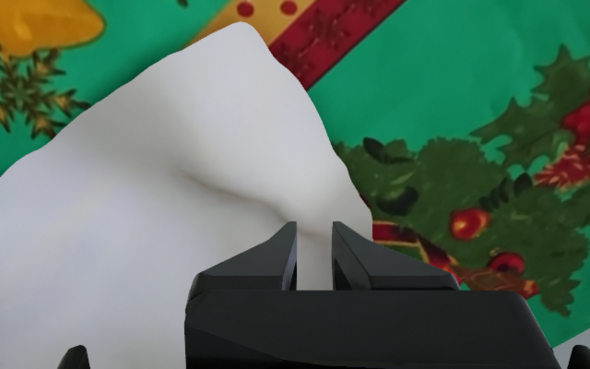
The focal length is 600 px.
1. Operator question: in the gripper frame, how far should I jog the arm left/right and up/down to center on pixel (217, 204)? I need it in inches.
1.6 in to the left, 0.8 in down
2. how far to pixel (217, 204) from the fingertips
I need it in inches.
2.9 in
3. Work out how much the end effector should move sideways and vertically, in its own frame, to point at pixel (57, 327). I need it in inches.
4.8 in to the left, 3.3 in down
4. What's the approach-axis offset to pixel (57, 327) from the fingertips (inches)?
2.1 in
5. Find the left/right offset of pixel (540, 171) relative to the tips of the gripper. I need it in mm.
100 mm to the right
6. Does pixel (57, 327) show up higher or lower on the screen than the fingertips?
lower
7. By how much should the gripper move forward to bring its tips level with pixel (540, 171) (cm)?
6.2 cm
